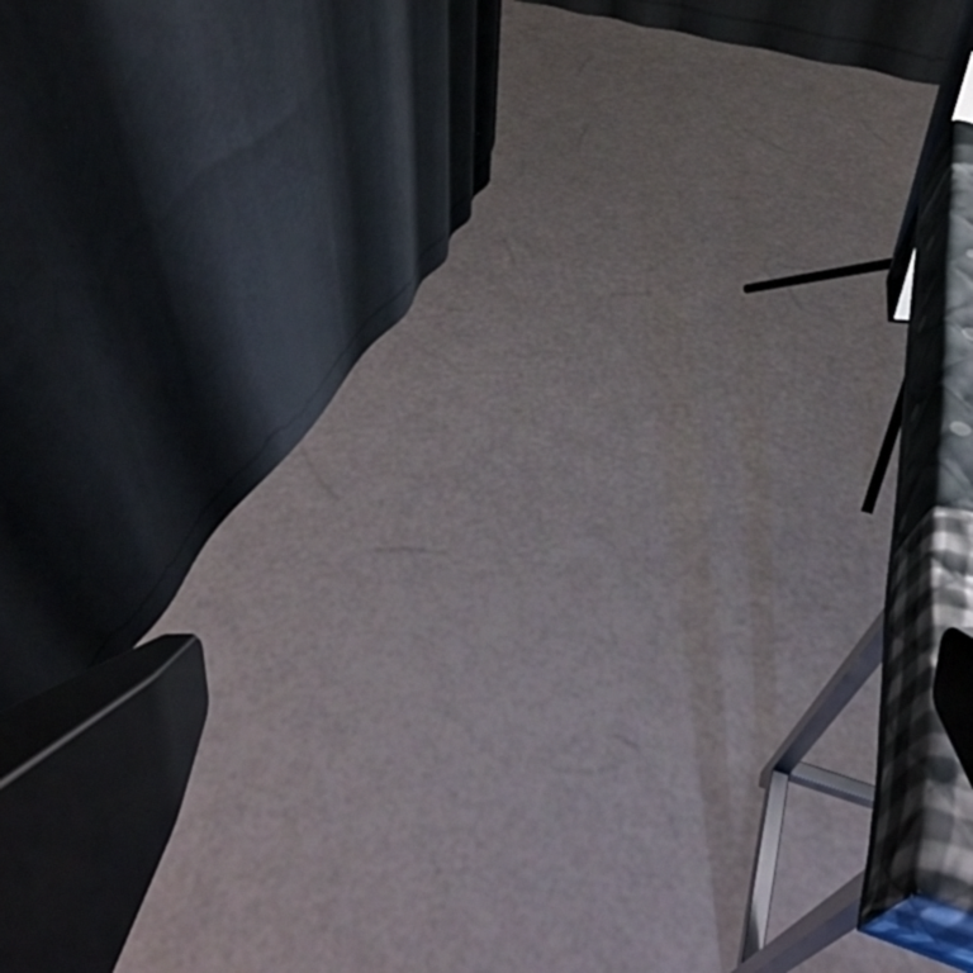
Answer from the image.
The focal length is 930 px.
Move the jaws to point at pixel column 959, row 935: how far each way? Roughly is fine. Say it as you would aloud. Right by fifteen centimetres and down by nineteen centimetres
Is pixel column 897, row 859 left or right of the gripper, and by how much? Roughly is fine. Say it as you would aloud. Right by fourteen centimetres
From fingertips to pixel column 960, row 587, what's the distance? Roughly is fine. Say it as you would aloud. Thirty-three centimetres
